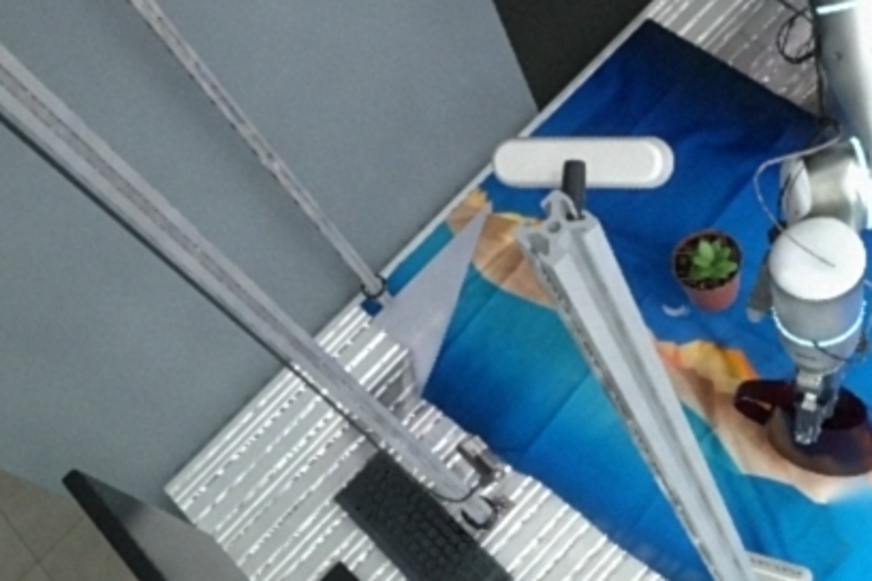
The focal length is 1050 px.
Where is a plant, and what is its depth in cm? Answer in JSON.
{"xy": [710, 287], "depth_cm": 161.6}
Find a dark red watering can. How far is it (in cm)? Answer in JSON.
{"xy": [838, 443], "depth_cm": 146.0}
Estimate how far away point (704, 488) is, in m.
0.79
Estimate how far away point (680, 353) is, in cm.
168.8
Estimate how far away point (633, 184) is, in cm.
50.9
